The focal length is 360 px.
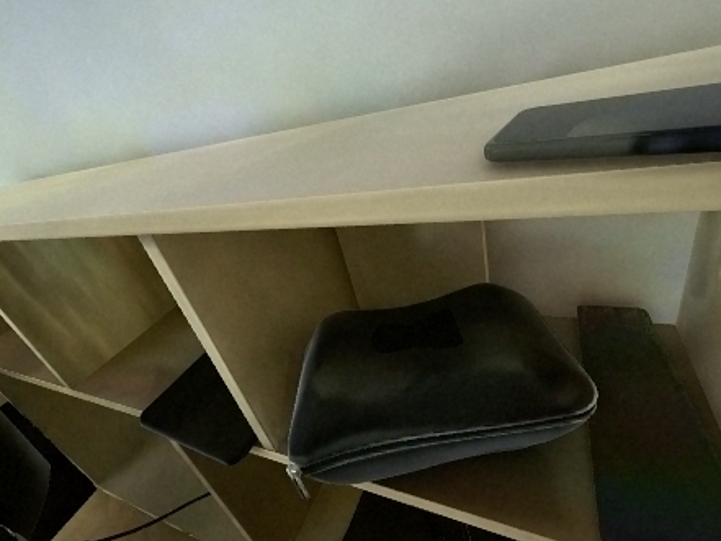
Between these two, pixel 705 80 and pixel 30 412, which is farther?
pixel 30 412

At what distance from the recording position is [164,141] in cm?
57.5

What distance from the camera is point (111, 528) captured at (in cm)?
89.6

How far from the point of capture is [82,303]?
56.9 cm

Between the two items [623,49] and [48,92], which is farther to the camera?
[48,92]

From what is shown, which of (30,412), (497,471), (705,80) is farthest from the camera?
(30,412)

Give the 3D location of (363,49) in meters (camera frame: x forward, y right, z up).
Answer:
(0.387, 0.005, 0.248)

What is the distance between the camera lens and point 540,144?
139 mm

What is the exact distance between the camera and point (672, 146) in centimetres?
11.7

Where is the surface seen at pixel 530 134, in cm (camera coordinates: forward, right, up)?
(14.9, 7.3, 5.9)

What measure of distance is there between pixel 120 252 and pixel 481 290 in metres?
0.596

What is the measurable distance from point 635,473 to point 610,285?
22.4 centimetres

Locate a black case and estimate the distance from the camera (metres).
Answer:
[414, 402], 0.274 metres

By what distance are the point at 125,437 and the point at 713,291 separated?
1.293m

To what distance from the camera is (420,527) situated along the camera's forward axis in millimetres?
719

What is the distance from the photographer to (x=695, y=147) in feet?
0.374

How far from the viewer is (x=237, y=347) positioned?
1.093 ft

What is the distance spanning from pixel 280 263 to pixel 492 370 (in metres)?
0.230
